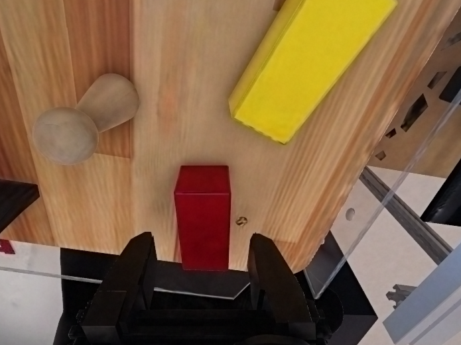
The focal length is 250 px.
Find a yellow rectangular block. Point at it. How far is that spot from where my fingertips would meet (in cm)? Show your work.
Where the fingertips would meet: at (202, 248), depth ≈ 13.7 cm
Yellow rectangular block: at (322, 2), depth ≈ 8.2 cm
Ahead = object depth - fingertip depth = 8.2 - 13.7 = -5.5 cm
Right of the fingertips ≈ 4.1 cm
Down from the fingertips ≈ -9.6 cm
Distance = √(ahead² + right² + down²) = √((-5.5)² + 4.1² + (-9.6)²) = 11.8 cm
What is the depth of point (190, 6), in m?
0.11
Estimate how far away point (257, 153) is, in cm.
14.5
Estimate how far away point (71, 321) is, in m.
0.32
